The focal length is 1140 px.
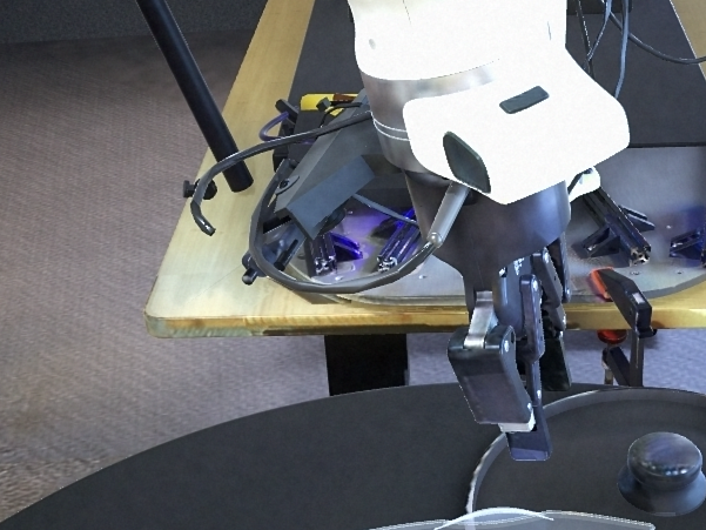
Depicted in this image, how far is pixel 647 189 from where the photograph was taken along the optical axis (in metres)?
1.197

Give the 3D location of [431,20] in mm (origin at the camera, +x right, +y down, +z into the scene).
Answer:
(33, -101, 476)

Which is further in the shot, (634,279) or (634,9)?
(634,9)

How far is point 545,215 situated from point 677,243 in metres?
0.605

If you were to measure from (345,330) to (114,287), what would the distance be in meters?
1.473

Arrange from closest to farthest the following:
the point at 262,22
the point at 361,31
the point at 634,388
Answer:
the point at 361,31 < the point at 634,388 < the point at 262,22

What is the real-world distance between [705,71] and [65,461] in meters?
1.254

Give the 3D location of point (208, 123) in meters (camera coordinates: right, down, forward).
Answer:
(-0.156, -0.152, 1.240)

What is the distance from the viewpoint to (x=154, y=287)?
1.144 metres

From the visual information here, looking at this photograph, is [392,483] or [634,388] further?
[634,388]

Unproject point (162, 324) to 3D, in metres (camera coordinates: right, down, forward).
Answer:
(-0.183, 0.058, 1.101)

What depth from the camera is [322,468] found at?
2.837ft

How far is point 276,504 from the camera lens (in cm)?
83.6

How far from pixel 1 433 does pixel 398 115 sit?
1763 mm

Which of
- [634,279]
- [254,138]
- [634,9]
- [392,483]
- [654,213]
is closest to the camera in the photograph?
[392,483]

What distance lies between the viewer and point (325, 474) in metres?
0.859

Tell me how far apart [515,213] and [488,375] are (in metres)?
0.077

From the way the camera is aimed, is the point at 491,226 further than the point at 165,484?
No

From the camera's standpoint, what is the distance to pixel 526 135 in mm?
463

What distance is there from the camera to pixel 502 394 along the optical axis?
545 mm

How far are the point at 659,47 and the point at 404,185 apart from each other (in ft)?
1.718

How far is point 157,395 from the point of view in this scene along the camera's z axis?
7.060 ft

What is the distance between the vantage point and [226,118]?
146.5 cm
